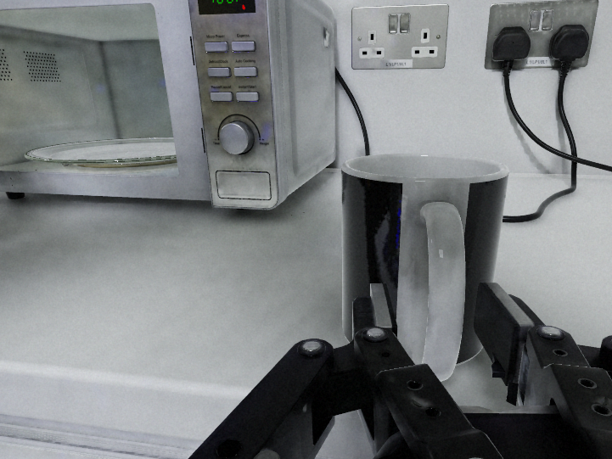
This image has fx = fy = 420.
What's the depth of the point at 84,33 in this frame? A rough figure will do. Answer: 27 inches
Report the depth value at the black plug near 517,40. A rough figure will do. Answer: 23 inches
Judging by depth only, is the wall socket near 400,55 nearer to the viewer than the power cable near 570,190? Answer: no
What is the direct line distance between the glass turntable plate near 96,155 and the wall socket near 400,55? A rough figure will do. Answer: 18 inches
The point at 317,85 — depth? A rough figure will do. Answer: 22 inches
Now find how far the point at 352,248 is from the power cable near 570,190. A rough figure will do. Answer: 19 inches
Say how far the point at 255,26 is from the black plug near 517,40. A rough figure will do. Answer: 16 inches
Work out how far the glass turntable plate near 96,155 is from the camera's viewpoint. A rough figure will do. Answer: 24 inches
